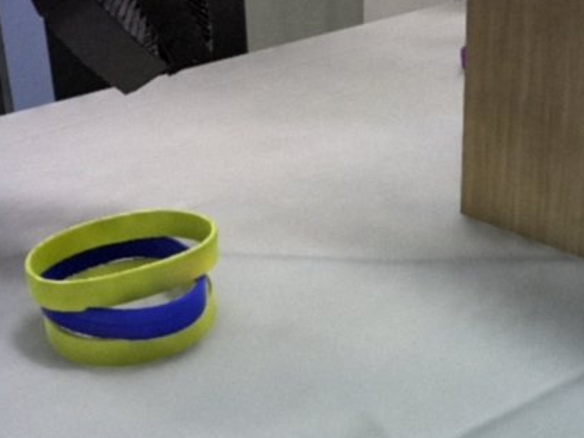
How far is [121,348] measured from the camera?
0.306 metres

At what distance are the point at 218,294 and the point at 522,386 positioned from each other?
0.128 m

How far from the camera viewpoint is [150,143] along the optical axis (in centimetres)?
55.2

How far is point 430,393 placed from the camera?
28.8 cm

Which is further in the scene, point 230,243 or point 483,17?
point 230,243

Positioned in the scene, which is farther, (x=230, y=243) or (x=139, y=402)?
(x=230, y=243)

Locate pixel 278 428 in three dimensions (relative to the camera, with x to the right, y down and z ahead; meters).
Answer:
(-0.004, 0.065, 0.273)

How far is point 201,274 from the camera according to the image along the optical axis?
32.1 centimetres

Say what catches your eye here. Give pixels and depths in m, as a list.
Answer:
- yellow wristband (44,291): 0.307 m
- blue wristband (94,319): 0.304 m

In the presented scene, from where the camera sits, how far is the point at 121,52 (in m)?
0.343

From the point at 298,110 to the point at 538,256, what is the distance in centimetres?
26.9

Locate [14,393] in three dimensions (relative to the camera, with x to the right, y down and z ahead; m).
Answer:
(-0.095, 0.060, 0.295)

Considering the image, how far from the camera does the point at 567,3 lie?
0.345 meters

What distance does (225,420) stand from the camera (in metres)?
0.278

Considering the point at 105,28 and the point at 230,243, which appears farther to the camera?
the point at 230,243

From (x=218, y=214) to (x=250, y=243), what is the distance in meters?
0.042

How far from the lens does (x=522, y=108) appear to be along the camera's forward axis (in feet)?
1.235

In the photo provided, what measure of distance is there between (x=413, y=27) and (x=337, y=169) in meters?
0.430
